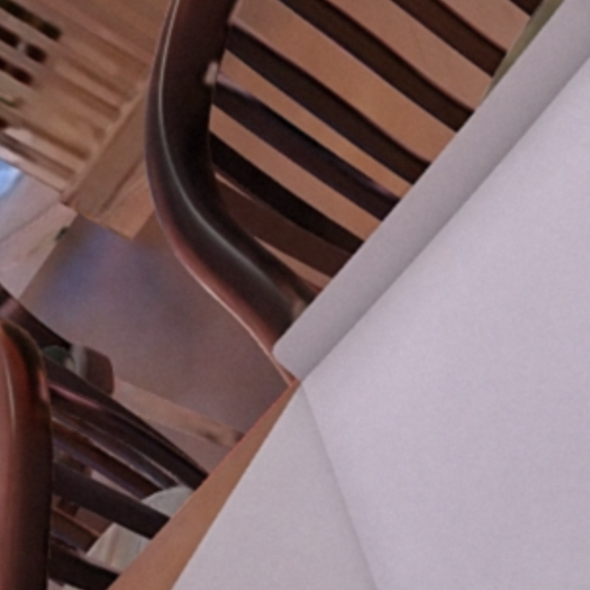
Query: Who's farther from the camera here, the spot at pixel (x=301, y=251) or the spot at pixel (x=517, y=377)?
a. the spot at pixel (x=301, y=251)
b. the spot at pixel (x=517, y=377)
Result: a
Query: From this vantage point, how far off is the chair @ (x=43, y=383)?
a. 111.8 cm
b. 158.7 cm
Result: a
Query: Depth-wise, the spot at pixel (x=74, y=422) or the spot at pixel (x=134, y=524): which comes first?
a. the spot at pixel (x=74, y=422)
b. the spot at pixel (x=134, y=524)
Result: b
